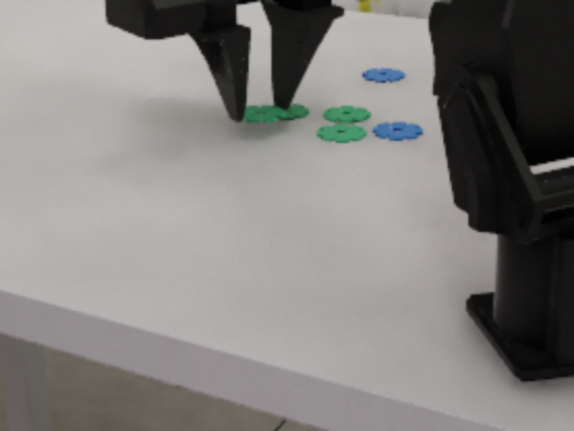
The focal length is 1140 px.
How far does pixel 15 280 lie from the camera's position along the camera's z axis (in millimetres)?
569

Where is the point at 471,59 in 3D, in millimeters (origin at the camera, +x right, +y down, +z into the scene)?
(75, -64, 464)

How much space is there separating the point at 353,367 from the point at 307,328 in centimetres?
3.9

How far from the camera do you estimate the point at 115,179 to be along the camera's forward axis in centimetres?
69.1

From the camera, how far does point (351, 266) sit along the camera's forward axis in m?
0.580

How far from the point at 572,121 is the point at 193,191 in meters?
0.274

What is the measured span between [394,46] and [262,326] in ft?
1.578

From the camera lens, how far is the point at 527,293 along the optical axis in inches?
18.78

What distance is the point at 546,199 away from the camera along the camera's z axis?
1.436 ft

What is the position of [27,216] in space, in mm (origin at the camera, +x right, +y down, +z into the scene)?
(-146, 1, 642)

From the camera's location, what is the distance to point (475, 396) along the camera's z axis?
18.56 inches

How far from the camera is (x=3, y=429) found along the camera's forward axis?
1746 millimetres

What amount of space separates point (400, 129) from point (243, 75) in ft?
0.381

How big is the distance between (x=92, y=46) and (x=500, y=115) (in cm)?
59.1

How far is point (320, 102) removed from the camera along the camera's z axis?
0.821m

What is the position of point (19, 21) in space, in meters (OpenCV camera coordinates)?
(-0.252, -0.182, 1.058)

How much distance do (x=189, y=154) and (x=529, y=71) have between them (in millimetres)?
324

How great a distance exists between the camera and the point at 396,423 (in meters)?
0.475
